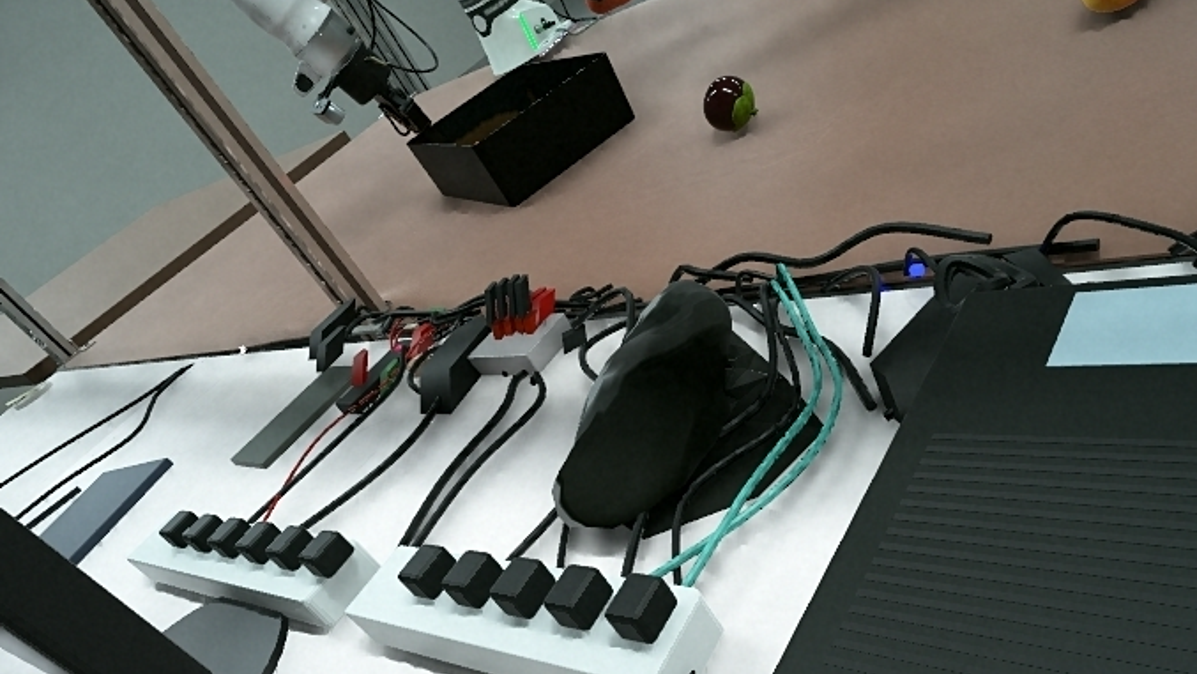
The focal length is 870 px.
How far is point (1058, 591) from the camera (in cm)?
34.1
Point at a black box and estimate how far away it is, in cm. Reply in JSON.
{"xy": [561, 114], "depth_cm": 118.9}
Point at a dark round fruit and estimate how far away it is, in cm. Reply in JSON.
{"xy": [727, 114], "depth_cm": 98.5}
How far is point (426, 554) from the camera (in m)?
0.55
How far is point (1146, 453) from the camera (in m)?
0.37
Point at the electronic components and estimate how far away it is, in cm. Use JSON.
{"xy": [446, 374], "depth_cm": 82.8}
